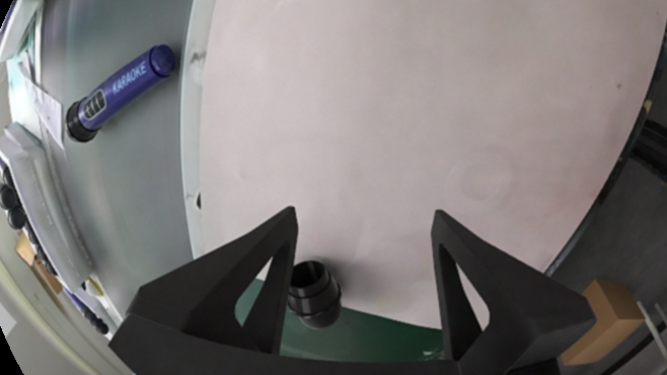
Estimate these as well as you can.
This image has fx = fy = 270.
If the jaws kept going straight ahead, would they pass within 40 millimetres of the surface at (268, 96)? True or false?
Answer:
false
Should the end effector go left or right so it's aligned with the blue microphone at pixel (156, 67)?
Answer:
left
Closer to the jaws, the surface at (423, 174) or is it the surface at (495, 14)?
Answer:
the surface at (423, 174)
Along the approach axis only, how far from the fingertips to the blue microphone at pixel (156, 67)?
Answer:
90 millimetres
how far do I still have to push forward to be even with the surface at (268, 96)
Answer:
92 millimetres
